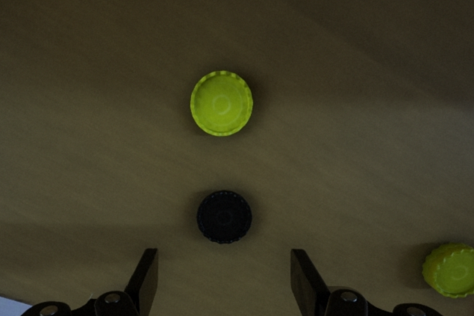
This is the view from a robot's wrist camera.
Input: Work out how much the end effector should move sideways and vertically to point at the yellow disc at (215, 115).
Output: 0.5 centimeters to the left, 7.1 centimeters up
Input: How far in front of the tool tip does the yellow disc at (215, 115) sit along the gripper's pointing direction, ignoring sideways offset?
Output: ~2.5 centimeters
